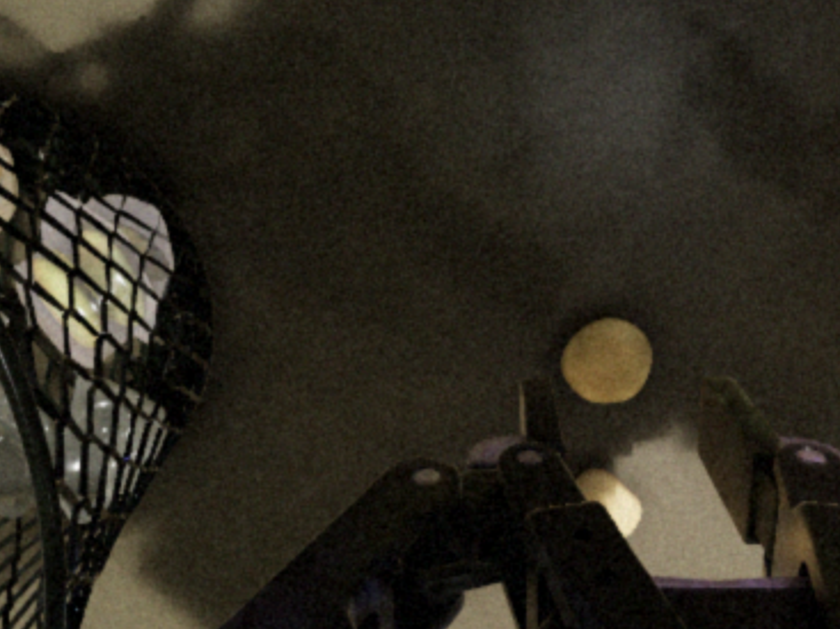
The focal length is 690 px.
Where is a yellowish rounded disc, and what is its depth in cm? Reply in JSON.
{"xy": [603, 371], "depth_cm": 18.8}
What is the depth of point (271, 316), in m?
0.193
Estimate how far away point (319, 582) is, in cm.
9.3
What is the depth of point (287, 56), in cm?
17.5
